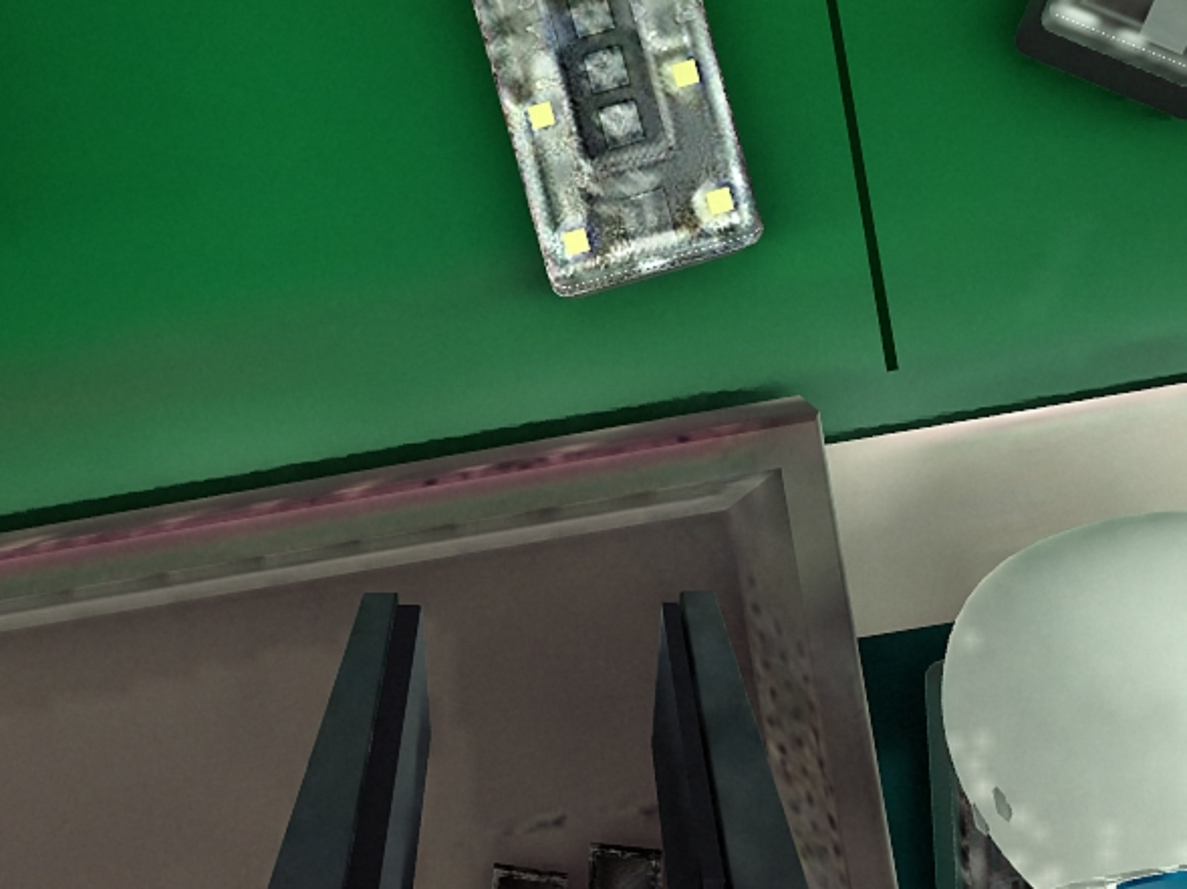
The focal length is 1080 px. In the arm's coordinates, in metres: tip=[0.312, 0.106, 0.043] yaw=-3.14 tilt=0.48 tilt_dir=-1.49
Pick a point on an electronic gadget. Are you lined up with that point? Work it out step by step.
Electronic gadget: pixel (635, 55)
Going straight down, the gripper lands at: (558, 553)
Error right in the picture ≈ 0.015 m
Error up in the picture ≈ 0.099 m
Picture right, in the arm's axes = (cos(yaw), sin(yaw)) = (cos(-3.14), sin(-3.14)) = (-1.000, -0.002)
Picture up, in the arm's axes = (-sin(yaw), cos(yaw)) = (0.002, -1.000)
Move = error right × picture right + error up × picture up = 0.015 × (-1.000, -0.002) + 0.099 × (0.002, -1.000) = (-0.015, -0.099) m
Goal = tip + move = (0.312, 0.106) + (-0.015, -0.099) = (0.297, 0.007) m
Distance to move = √((-0.015)² + (-0.099)²) = 0.100 m
Lined up (within 0.02 m)? 0.100 ≥ 0.02, so no
